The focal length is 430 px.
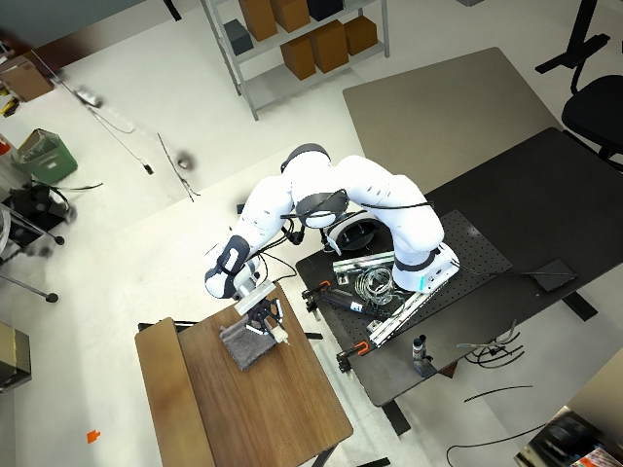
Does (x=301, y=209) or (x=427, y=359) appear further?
(x=427, y=359)

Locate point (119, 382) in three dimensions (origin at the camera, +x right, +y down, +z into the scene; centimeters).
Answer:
(-105.4, 81.9, 238.2)

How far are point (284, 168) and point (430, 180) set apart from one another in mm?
1892

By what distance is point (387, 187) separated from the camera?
1.039m

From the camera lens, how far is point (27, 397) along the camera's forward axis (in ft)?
8.014

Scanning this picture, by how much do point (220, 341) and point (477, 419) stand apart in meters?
1.202

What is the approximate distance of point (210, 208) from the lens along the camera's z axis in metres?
2.993

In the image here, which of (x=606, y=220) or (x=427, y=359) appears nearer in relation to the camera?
(x=427, y=359)

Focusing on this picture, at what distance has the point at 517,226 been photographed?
5.137 ft

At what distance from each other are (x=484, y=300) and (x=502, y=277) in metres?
0.108

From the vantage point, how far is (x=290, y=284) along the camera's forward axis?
2522 millimetres

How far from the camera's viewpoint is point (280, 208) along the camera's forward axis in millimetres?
1018

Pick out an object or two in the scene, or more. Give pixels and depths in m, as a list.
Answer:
- headset (354, 223): 1.541 m
- black cylinder (356, 303): 1.449 m

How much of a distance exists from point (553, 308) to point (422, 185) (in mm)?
1026

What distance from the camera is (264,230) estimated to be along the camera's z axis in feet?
3.509

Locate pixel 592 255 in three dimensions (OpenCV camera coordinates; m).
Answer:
(0.935, 0.073, 1.447)

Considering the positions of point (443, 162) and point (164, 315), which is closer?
point (164, 315)

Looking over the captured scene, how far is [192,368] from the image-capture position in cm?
157.9
